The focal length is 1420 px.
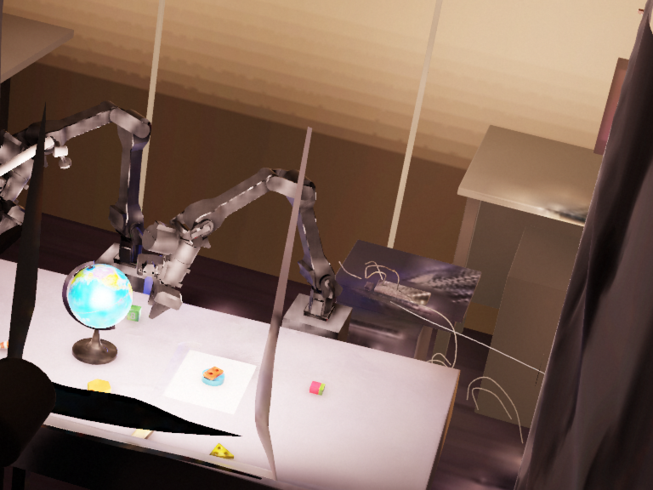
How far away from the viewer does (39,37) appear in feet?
15.94

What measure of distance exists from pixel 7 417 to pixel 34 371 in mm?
111

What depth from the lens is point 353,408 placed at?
3106 millimetres

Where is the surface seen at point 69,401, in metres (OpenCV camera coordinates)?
(-0.468, 0.285, 2.567)

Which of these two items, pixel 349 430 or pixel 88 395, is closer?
pixel 88 395

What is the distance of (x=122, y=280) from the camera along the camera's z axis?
3.04 meters

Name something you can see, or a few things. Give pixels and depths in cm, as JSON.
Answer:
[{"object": "globe", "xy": [105, 307], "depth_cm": 301.3}]

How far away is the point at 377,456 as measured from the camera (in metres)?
2.96

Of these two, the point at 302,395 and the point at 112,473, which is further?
the point at 302,395

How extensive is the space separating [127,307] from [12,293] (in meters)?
0.40

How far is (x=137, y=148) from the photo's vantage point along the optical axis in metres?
3.38

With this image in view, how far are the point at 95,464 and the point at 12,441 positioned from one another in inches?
28.71

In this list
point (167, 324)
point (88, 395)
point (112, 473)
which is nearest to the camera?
point (88, 395)

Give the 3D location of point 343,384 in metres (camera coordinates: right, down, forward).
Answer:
(0.039, 0.315, 3.188)

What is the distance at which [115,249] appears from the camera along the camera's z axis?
11.797ft

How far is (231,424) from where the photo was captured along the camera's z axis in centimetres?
297.5

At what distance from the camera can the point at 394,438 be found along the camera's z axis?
302.8cm

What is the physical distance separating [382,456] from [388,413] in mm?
171
